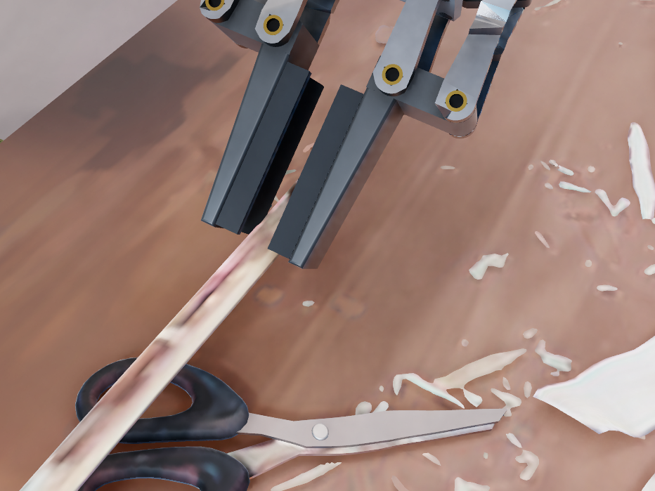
<question>Give the depth of the black handled scissors @ (x=365, y=435) relative to the camera. Give it in cm. Number only.</question>
<answer>26.0</answer>
<question>Estimate depth: the cream scrap @ (x=497, y=358). Give it in cm. Number only.</question>
<answer>28.4</answer>
<question>Let me check the distance from the thin pale stick @ (x=171, y=351) to the cream scrap @ (x=497, y=358). Give it in cm. Number only.</question>
<answer>12.0</answer>
<question>what is distance of the thin pale stick @ (x=171, y=351) to the camera
Give it in cm. Number only.</question>
<answer>22.5</answer>
<question>Is it the point at (x=431, y=104) or the thin white strip @ (x=640, y=150) that's closer to the camera?</question>
<answer>point at (x=431, y=104)</answer>
<question>Give me the depth of the point at (x=75, y=468). Give it in cm. Number only.</question>
<answer>19.9</answer>
